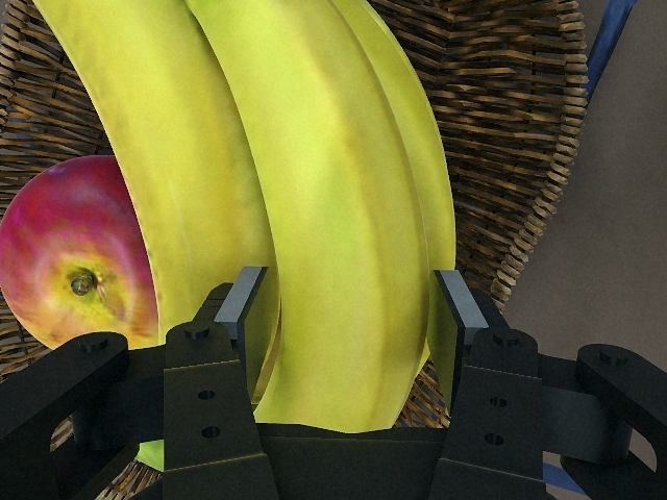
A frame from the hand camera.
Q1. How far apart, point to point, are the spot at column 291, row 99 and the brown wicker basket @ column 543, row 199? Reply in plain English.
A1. 11.4 cm

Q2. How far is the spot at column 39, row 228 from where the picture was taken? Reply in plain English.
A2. The depth is 17.6 cm.

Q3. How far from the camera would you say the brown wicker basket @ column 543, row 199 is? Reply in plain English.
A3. Somewhere near 20.3 cm.

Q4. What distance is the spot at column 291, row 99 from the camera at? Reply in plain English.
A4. That's 12.8 cm.

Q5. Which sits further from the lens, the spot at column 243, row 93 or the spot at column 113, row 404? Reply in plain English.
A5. The spot at column 243, row 93 is farther.

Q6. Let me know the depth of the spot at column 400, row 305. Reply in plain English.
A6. Roughly 13.3 cm from the viewpoint.

